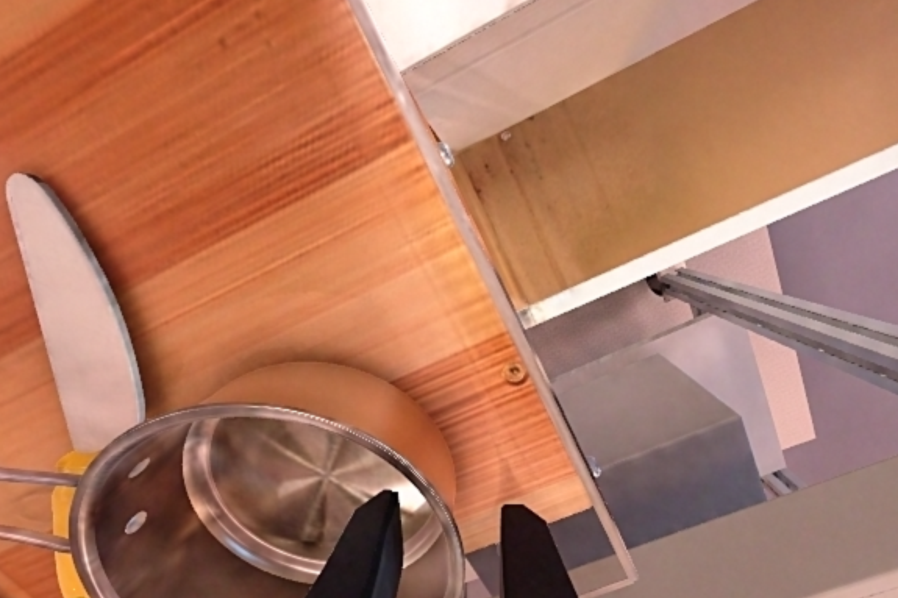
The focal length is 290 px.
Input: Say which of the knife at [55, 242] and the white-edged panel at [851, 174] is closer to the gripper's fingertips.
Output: knife
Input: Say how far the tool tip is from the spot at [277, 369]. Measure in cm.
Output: 6.8
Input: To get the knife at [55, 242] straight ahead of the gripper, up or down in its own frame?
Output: up
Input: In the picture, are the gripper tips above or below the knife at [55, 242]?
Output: below
